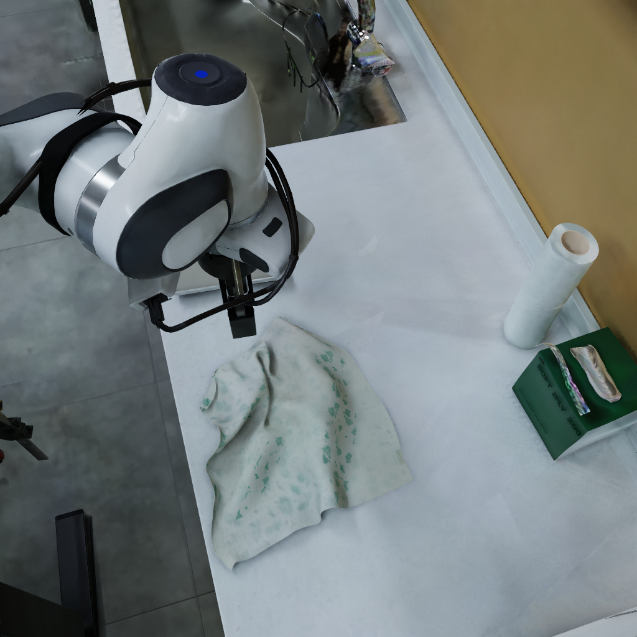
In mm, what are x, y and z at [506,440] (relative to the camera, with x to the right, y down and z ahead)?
(261, 170, 889)

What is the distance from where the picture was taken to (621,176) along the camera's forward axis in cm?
82.3

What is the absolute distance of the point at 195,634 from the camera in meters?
1.519

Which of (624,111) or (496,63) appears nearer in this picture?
(624,111)

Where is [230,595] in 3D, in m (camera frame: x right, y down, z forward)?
(-0.107, 0.337, 0.778)

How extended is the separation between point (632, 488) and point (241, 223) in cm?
65.3

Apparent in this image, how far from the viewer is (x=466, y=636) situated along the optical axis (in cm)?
76.5

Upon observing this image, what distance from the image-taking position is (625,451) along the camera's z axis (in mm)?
888

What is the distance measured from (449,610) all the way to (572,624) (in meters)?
0.150

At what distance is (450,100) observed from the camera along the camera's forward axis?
1.192 m

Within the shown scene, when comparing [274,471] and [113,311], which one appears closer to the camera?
[274,471]

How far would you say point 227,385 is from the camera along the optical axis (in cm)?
90.3

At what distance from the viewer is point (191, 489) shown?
1689 mm

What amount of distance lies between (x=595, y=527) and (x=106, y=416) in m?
1.342

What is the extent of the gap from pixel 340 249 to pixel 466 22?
460 mm

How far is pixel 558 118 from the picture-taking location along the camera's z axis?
36.33 inches
